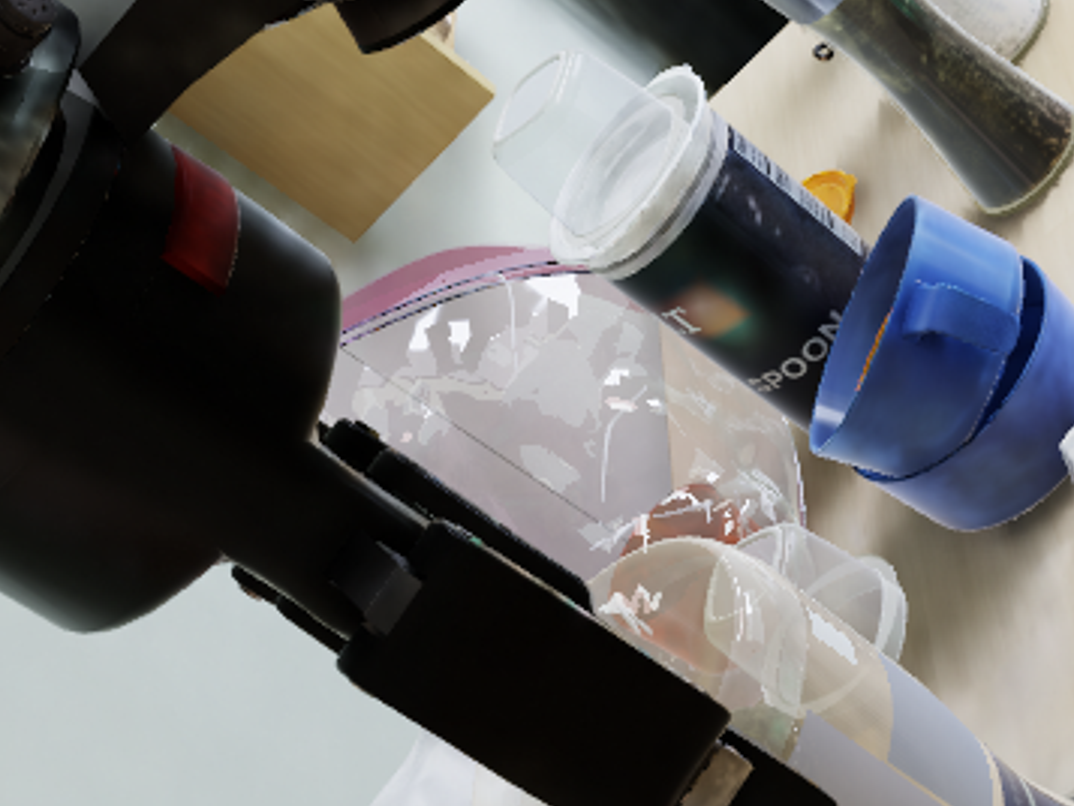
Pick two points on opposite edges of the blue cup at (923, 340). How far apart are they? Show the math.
Actual size ≈ 9.9 cm
Endpoints: (869, 468), (974, 225)
Size in pixels = √((974 - 869)² + (468 - 225)²) = 265 px
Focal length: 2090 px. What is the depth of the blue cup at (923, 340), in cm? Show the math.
Distance = focal length × actual size / size in pixels = 2090 × 9.9 / 265 = 78.1 cm
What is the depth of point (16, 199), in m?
0.30
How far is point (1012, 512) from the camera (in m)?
0.81
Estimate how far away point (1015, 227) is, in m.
0.93
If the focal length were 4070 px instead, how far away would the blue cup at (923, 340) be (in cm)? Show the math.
Distance = focal length × actual size / size in pixels = 4070 × 9.9 / 265 = 152.0 cm
